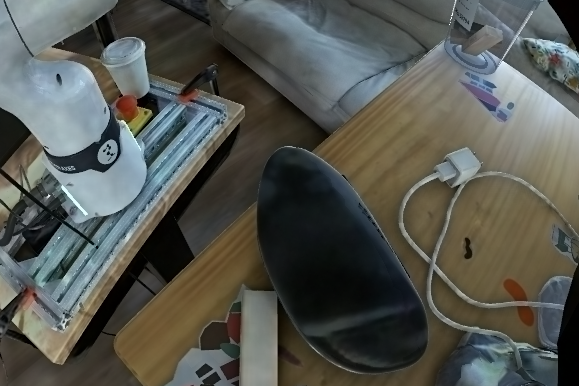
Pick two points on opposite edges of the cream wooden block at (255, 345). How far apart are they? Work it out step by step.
Actual size ~ 2.4 cm
Opposite edges: (240, 345), (277, 345)
Size in the image = 277 - 240 = 37 px
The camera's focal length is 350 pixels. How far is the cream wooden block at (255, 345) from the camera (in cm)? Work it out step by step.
Depth = focal length * actual size / size in the image = 350 * 2.4 / 37 = 22.7 cm
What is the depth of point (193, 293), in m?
0.253
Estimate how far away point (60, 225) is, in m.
0.536
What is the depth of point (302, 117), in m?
1.590
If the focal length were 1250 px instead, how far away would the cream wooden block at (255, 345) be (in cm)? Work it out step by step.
Depth = focal length * actual size / size in the image = 1250 * 2.4 / 37 = 81.1 cm
